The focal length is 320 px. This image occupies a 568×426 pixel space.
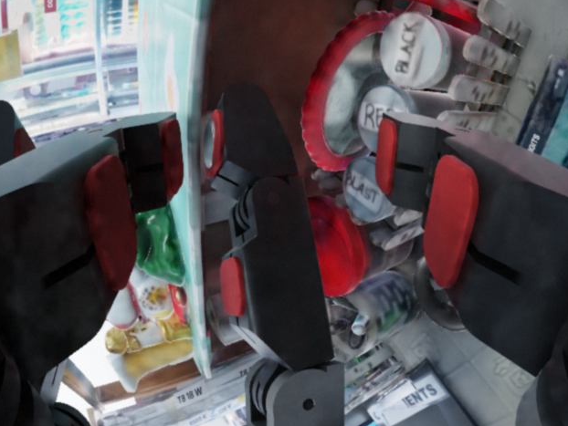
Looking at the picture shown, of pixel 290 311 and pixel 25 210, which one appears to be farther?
pixel 290 311

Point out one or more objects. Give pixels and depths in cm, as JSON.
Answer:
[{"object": "black clipboard", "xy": [416, 420], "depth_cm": 40.4}]

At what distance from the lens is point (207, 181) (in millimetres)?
318

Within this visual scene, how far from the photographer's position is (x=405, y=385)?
1.355ft

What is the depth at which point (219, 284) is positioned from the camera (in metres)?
0.444

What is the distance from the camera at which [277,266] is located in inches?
5.32

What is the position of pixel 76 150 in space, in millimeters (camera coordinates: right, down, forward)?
(-56, -17, 72)

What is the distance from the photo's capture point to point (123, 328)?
321mm

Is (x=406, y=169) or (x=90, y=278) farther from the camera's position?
(x=406, y=169)

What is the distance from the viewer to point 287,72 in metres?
0.281

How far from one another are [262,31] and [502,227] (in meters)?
0.252

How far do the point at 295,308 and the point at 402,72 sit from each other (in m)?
0.182

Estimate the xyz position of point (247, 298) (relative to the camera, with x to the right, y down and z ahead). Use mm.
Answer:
(-15, 36, 128)

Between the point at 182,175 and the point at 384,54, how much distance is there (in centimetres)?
17.5

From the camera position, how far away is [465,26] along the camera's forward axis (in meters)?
0.237

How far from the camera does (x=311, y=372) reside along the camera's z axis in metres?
0.129

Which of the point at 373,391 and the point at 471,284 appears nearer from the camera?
the point at 471,284

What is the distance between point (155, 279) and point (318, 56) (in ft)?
0.942
